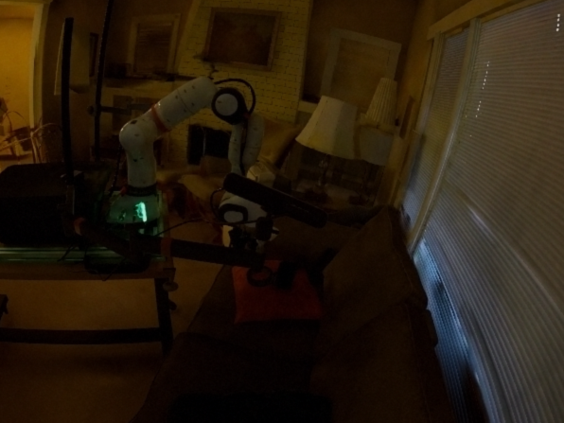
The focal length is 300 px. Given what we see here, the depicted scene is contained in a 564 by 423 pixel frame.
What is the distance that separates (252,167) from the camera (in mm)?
1878

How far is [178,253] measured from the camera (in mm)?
482

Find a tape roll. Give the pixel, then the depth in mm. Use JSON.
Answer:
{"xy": [263, 282], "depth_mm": 1118}

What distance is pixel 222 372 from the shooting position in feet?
3.04

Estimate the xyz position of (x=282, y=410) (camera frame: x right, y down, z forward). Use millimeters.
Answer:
(4, 540, 678)

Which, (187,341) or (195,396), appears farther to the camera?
(187,341)

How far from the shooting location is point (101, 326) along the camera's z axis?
141.0 centimetres

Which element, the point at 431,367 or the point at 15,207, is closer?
the point at 431,367

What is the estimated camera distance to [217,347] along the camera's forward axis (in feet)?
3.36

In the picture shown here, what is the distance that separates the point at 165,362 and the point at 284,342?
493 mm

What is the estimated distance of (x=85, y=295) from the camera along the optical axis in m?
1.57

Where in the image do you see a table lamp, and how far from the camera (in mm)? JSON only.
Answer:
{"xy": [327, 122], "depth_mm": 1917}

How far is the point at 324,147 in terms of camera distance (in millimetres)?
1914

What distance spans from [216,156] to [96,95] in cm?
163.2

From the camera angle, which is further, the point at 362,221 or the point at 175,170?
the point at 175,170

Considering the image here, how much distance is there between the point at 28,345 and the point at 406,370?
1.82 m

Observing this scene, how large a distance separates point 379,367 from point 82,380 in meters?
1.39

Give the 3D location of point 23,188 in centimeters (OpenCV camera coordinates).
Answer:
(-91.3, -8.7, 76.0)

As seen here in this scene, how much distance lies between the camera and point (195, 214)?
2.73m
